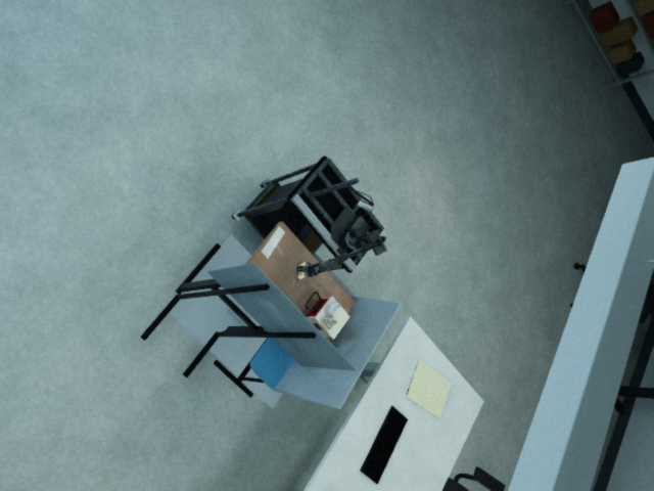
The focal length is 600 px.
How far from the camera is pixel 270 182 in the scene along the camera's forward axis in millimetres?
3492

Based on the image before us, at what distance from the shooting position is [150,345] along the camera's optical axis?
122.64 inches

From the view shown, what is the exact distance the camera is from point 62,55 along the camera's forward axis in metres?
3.018

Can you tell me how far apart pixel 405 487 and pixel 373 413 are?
432 mm

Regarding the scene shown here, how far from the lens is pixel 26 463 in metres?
2.719

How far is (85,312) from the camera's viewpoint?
115.87 inches

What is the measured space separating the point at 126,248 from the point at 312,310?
1.026 m

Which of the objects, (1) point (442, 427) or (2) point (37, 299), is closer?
(2) point (37, 299)

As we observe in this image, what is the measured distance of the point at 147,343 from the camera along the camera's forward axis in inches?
122.31

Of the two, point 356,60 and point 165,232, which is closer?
point 165,232

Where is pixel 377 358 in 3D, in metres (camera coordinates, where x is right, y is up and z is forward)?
(0.335, -0.747, 4.002)

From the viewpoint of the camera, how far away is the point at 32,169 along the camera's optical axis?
113.15 inches

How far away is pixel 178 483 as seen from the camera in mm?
3119

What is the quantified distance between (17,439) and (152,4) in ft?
7.619

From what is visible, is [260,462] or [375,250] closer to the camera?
[375,250]

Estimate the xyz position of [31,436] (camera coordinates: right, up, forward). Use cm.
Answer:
(-134.2, -86.5, 274.4)

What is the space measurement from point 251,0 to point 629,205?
3220 mm
